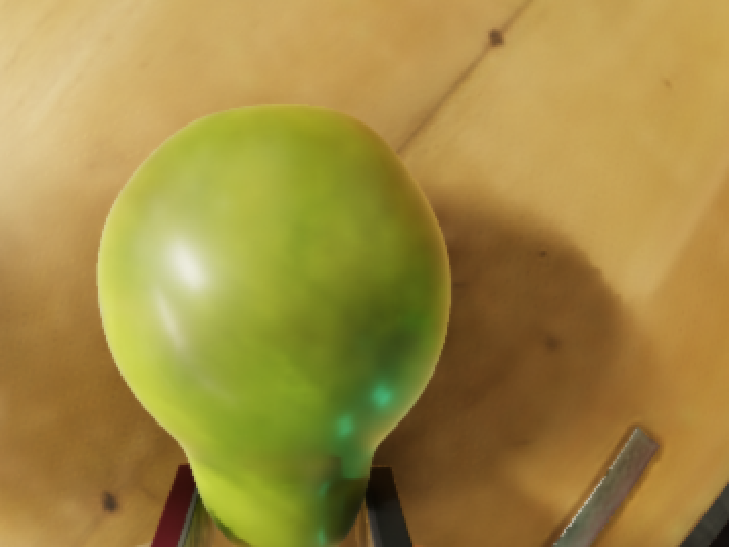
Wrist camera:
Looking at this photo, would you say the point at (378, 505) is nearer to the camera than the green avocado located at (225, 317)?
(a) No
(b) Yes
a
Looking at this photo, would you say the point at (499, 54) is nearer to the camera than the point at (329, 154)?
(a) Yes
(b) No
b
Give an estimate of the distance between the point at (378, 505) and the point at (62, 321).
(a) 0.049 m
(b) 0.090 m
b
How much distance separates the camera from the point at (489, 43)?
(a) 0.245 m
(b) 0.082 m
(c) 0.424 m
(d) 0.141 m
d
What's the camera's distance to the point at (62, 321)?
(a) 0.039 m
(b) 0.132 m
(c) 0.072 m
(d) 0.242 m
b
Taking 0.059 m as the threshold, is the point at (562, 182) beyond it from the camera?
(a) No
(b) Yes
b
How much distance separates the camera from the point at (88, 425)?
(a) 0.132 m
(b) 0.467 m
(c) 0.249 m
a
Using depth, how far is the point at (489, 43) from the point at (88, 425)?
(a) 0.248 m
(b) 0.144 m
b
